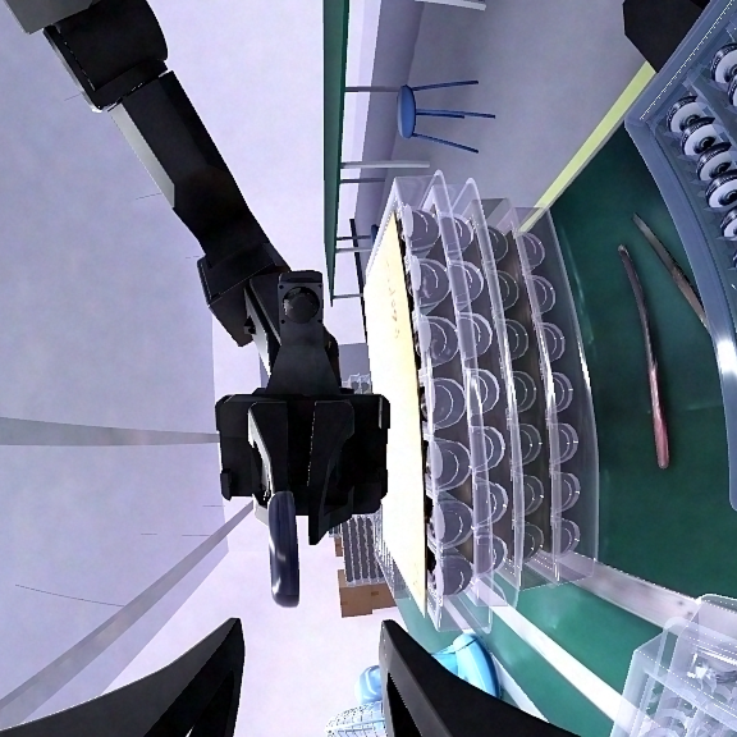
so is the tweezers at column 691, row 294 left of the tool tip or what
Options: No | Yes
No
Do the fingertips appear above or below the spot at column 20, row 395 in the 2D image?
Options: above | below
below
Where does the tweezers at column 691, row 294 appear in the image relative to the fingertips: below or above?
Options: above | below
above
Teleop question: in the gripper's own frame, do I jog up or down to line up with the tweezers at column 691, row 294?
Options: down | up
up
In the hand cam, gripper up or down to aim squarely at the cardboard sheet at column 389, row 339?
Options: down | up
up
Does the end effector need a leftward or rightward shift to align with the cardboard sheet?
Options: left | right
right
